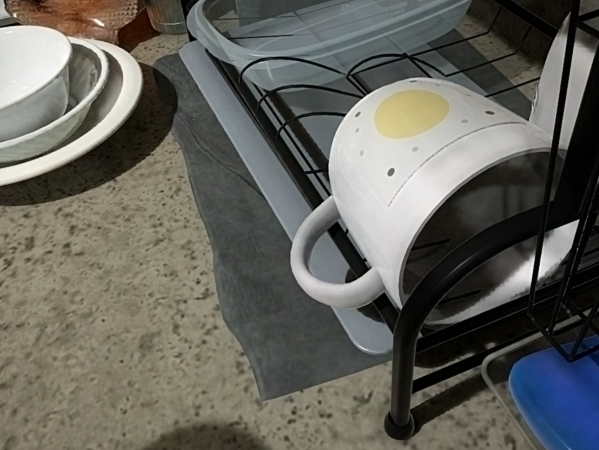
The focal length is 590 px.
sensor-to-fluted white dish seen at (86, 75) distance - 22 inches
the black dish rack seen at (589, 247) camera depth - 14 inches
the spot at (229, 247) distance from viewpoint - 17 inches
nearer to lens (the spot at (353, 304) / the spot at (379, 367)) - the spot at (353, 304)
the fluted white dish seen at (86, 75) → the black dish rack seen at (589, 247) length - 18 inches
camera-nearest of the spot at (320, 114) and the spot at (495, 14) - the spot at (320, 114)
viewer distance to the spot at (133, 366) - 15 inches
